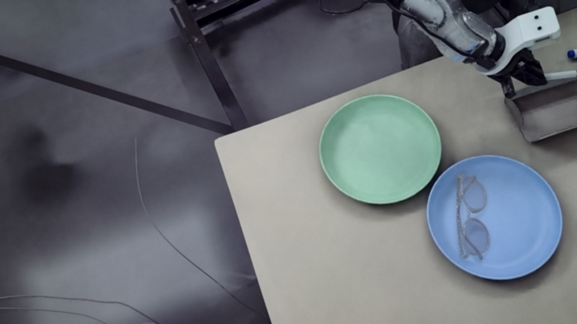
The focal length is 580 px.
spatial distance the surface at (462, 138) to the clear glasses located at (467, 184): 0.09 metres
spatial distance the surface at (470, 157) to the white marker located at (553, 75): 0.17 metres
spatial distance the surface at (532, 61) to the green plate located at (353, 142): 0.29 metres
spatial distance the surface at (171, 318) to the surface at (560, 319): 1.15 metres
